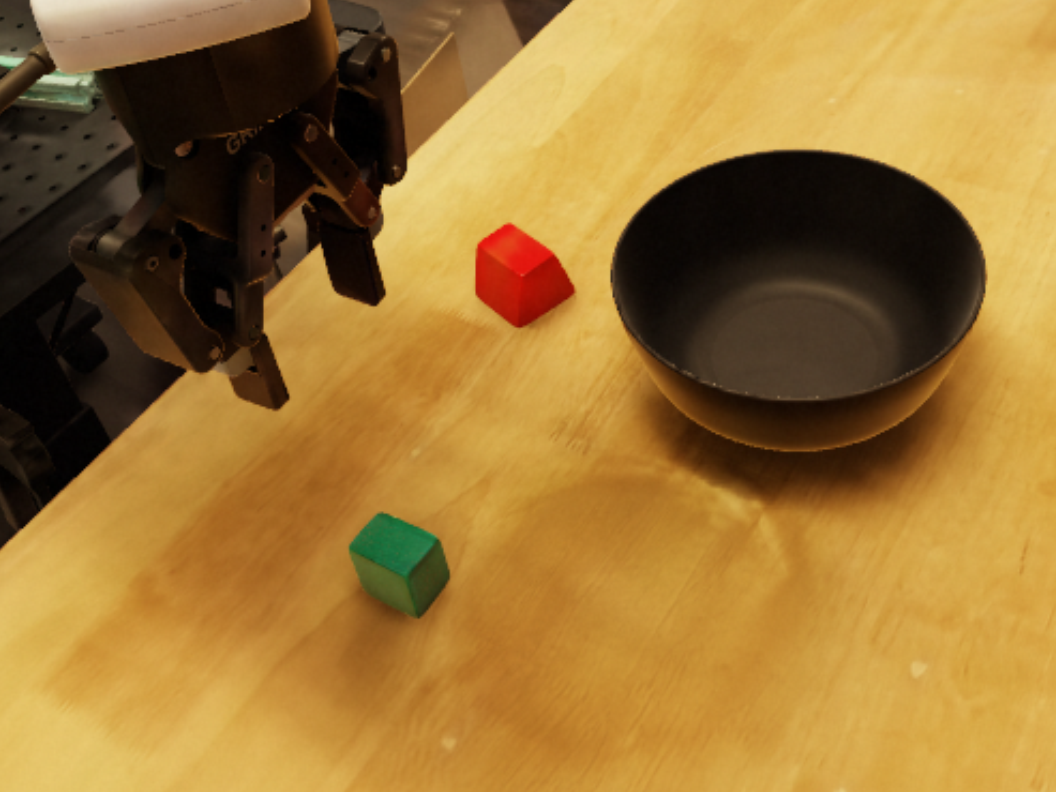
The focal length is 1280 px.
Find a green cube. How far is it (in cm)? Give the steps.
Pixel: (388, 568)
Endpoints: (353, 541), (445, 586)
Size in the image = sqrt((445 - 353)**2 + (586 - 541)**2) = 102 px
Physical size ~ 4.7 cm
Distance = focal length * physical size / size in the image = 1280 * 4.7 / 102 = 59.0 cm
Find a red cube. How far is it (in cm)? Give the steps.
Pixel: (521, 260)
Endpoints: (489, 235), (542, 314)
Size in the image = sqrt((542 - 489)**2 + (314 - 235)**2) = 95 px
Physical size ~ 5.0 cm
Distance = focal length * physical size / size in the image = 1280 * 5.0 / 95 = 67.4 cm
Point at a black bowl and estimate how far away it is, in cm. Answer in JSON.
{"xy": [810, 266], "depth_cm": 67.2}
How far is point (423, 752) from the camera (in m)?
0.513
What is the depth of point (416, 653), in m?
0.545
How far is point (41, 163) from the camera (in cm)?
87.3
